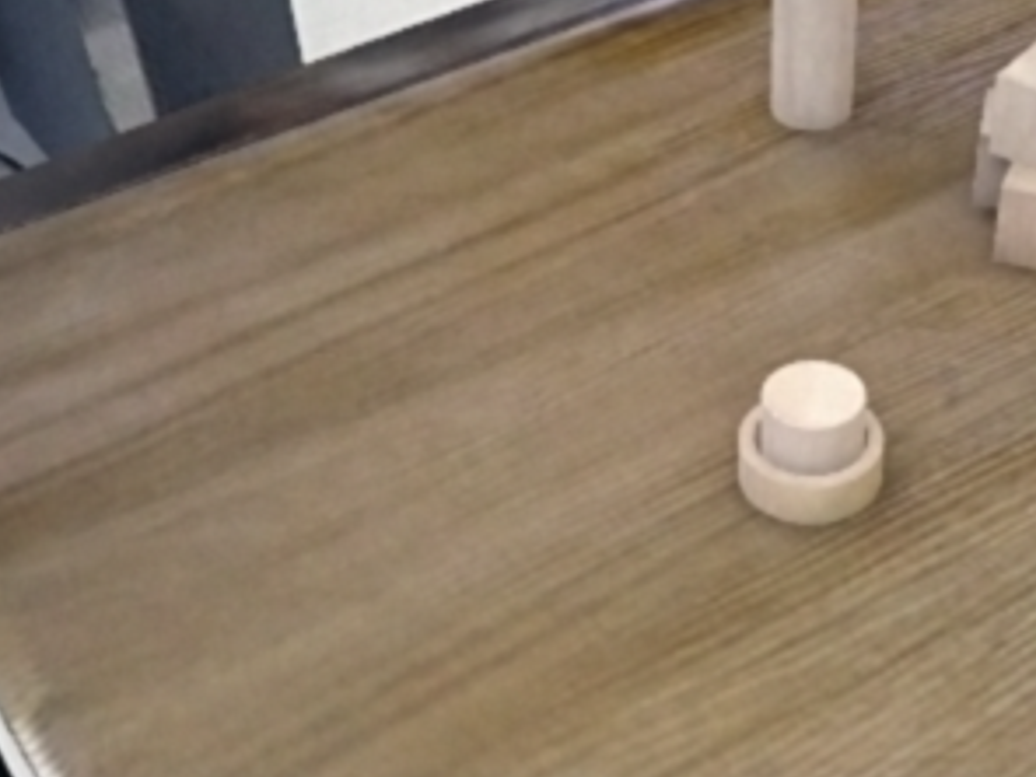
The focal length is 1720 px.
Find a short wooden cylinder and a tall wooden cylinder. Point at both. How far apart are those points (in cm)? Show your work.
Short wooden cylinder: pixel (806, 400), depth ≈ 47.0 cm
Tall wooden cylinder: pixel (806, 12), depth ≈ 59.3 cm
Offset across the image ≈ 14.1 cm
Depth offset = 59.3 - 47.0 = 12.3 cm
Straight-line distance = sqrt(offset across the image^2 + depth offset^2) = sqrt(14.1^2 + 12.3^2) = 18.7 cm
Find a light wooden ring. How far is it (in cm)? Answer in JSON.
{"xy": [775, 488], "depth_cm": 47.2}
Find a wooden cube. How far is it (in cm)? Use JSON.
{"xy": [1030, 239], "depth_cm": 55.5}
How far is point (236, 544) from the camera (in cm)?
47.7
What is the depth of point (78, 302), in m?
0.558
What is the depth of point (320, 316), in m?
0.550
